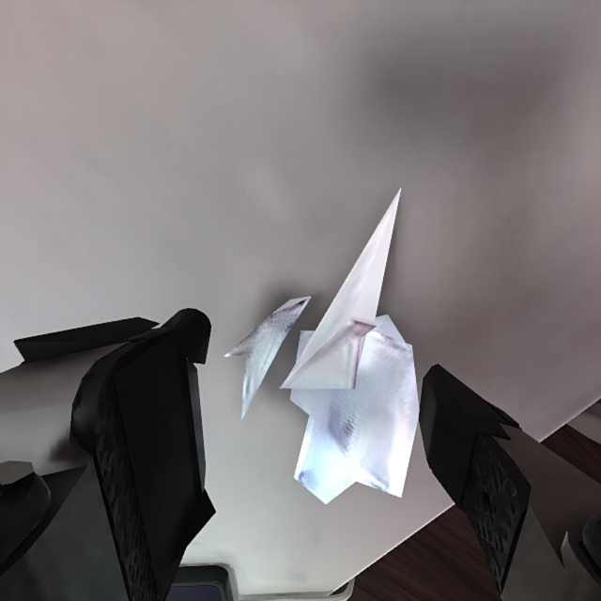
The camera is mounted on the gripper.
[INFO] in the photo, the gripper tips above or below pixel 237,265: Below.
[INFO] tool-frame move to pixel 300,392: Left by 6 millimeters, then down by 10 millimeters, then forward by 7 millimeters.
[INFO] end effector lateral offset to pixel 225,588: Left by 54 millimeters.
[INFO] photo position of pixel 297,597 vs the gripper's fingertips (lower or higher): Lower.
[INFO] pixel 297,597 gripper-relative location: Left by 8 millimeters, then down by 185 millimeters, then forward by 25 millimeters.
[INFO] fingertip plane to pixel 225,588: 20 millimeters.
